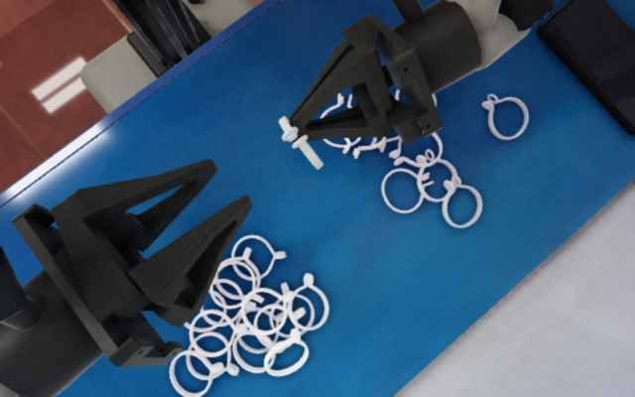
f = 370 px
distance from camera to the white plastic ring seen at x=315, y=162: 0.271 meters
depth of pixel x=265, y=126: 0.390 meters
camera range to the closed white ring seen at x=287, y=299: 0.349 meters
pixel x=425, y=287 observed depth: 0.394 meters
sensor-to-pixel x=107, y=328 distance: 0.178 meters
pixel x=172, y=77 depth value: 0.385 meters
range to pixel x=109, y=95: 0.923 meters
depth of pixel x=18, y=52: 1.108 meters
